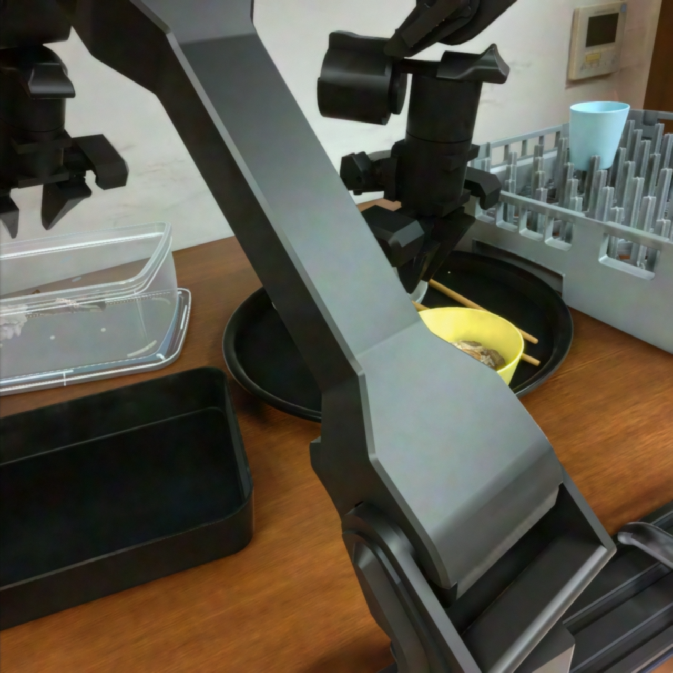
Is it the blue cup at (593, 126) or the clear plastic bin at (126, 287) that's closer to the camera?
The clear plastic bin.
What's the depth of the black rectangular bin at (74, 470) in this frame in millimetres?
452 mm.
Which is further off, the spot at pixel (612, 221) or the spot at pixel (211, 282)?
The spot at pixel (211, 282).
How far does the camera sit from the spot at pixel (356, 463) in millimetres?
188 mm.
Which is nearer in depth, the spot at pixel (400, 575) or the spot at pixel (267, 585)?
The spot at pixel (400, 575).
What distance is there between the clear plastic bin at (126, 287) and the black rectangular bin at (74, 470) in millimetres?
175 mm.
